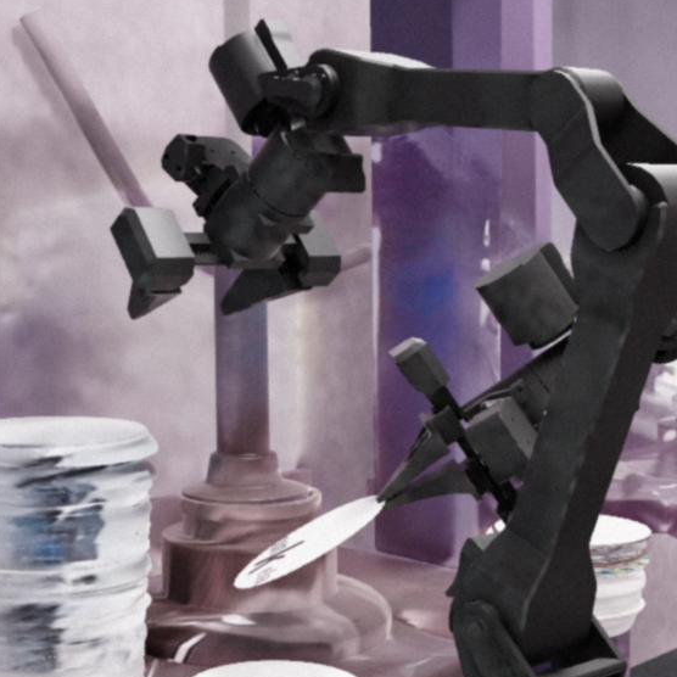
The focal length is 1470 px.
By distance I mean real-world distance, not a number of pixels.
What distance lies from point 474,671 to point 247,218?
0.353m

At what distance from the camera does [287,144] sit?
3.286 feet

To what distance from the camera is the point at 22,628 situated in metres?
1.058

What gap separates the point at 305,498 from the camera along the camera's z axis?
1.305 metres

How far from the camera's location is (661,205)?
781mm

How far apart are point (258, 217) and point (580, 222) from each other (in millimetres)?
291

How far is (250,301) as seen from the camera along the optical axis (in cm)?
115.1

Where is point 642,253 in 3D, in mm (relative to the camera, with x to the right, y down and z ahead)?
(160, -45, 790)

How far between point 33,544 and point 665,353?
49.6 cm

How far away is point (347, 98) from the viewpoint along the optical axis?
95.0 cm

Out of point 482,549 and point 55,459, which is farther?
point 55,459

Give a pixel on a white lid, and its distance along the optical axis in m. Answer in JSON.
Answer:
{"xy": [358, 512], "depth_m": 1.170}

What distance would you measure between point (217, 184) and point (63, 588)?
31.4 cm

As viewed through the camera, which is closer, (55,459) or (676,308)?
(676,308)

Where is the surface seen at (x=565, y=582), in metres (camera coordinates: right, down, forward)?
(0.134, 0.144, 0.885)

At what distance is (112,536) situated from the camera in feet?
3.532

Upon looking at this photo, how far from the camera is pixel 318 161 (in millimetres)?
993

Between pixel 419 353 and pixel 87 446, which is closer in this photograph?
pixel 87 446
